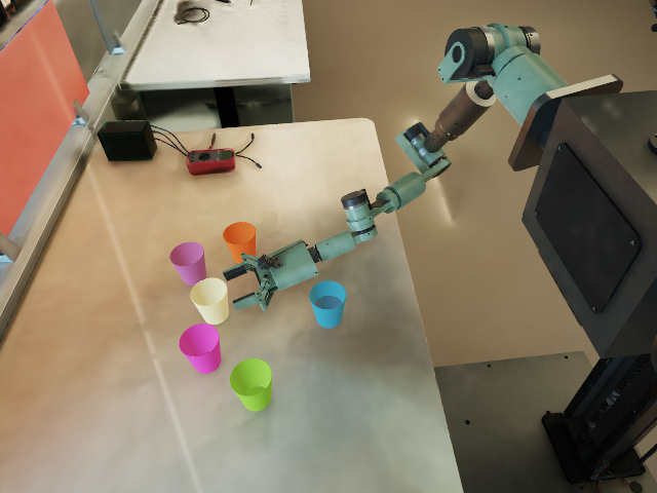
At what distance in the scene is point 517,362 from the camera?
1.40 metres

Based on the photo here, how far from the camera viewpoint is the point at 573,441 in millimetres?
1191

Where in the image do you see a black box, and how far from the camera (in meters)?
(137, 144), 1.480 meters

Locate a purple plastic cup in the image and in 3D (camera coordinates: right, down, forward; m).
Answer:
(195,272), at (-0.307, 0.060, 1.123)

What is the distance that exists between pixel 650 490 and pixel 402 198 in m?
0.91

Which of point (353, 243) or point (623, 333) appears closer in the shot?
point (623, 333)

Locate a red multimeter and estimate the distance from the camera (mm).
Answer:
(203, 165), 1436 mm

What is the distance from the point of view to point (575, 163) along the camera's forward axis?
2.090 feet

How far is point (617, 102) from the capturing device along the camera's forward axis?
2.129 feet

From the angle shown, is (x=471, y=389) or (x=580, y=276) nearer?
(x=580, y=276)

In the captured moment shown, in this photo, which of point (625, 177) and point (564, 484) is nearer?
point (625, 177)

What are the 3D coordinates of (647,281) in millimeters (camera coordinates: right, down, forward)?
(347, 39, 530)

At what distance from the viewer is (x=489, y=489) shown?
3.819 ft

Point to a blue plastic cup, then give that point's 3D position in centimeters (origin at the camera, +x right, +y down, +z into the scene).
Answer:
(324, 298), at (-0.8, 11.4, 107.0)

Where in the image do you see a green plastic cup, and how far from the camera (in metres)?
[247,384], 0.959 metres

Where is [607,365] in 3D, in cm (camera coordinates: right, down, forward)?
(59.9, 25.5, 104.6)

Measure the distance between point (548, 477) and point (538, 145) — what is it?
0.84 m

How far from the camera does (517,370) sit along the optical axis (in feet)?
4.54

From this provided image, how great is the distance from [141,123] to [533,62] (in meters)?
1.14

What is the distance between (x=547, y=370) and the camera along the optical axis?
4.526ft

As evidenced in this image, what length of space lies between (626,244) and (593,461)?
0.80 metres

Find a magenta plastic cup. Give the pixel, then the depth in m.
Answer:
[202,344], 1.017 m

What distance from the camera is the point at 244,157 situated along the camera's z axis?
4.974 feet
